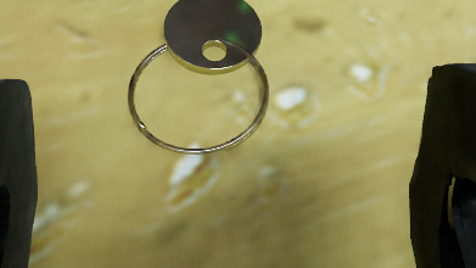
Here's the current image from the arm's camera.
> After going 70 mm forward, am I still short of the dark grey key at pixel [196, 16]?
Nope
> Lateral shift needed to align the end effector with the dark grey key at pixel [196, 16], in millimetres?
Left by 3 mm
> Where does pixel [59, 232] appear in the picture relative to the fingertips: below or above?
Below
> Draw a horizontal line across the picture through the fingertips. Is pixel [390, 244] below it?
Yep
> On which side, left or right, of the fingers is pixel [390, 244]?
Right
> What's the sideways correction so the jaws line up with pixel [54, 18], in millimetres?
Left by 27 mm
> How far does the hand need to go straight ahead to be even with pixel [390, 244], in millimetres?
~11 mm
